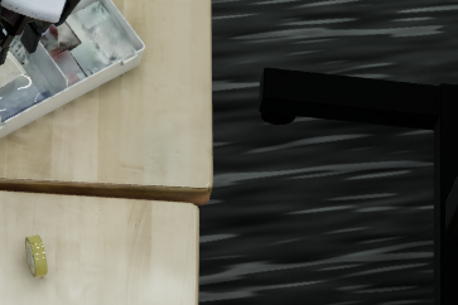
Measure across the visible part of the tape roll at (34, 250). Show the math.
True size ≈ 4.5 cm
Opposite edges: (32, 235), (40, 276)
Apparent size = sqrt((40 - 32)^2 + (276 - 235)^2) = 42 px
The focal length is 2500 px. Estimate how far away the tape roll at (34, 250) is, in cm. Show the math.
Depth = focal length * true size / apparent size = 2500 * 4.5 / 42 = 267.9 cm
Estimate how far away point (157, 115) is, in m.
2.850
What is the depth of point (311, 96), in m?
3.849
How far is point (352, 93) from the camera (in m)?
3.859
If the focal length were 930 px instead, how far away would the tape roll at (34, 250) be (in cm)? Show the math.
Depth = focal length * true size / apparent size = 930 * 4.5 / 42 = 99.6 cm
